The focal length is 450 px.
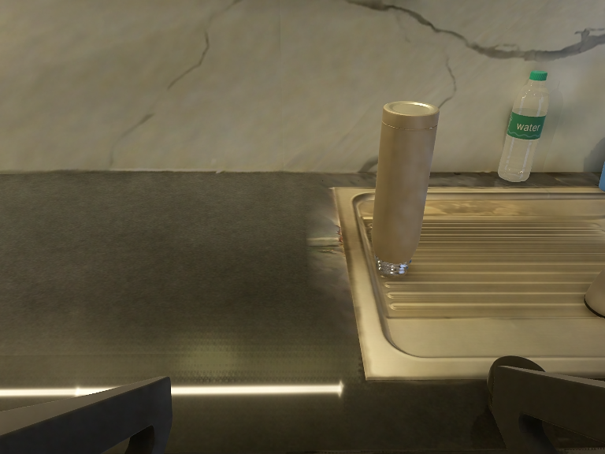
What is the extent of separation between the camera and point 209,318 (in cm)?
54.2

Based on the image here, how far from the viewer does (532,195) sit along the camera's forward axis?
0.84 meters

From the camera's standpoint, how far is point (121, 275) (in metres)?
0.62

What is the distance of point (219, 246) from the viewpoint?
68.1 cm

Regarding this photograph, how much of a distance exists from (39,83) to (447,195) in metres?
0.79

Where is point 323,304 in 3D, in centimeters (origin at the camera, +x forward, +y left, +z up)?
(56.3, -2.6, -9.8)

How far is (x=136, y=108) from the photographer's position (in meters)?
0.85

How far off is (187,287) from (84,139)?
18.68 inches

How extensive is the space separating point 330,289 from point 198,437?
0.824 ft

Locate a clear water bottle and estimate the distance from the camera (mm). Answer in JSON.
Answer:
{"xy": [521, 128], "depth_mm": 828}

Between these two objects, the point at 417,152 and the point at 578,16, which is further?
the point at 578,16

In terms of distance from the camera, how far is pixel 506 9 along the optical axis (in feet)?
2.55

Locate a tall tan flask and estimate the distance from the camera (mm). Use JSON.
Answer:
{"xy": [401, 146], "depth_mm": 522}

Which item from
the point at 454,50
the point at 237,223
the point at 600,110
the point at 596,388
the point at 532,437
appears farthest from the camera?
the point at 600,110

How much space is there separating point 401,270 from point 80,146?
2.216 ft

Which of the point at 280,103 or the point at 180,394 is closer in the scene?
the point at 180,394

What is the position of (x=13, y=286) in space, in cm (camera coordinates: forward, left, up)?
(59.4, 38.4, -7.9)

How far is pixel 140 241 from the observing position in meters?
0.69

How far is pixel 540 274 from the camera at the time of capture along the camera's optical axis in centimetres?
63.7
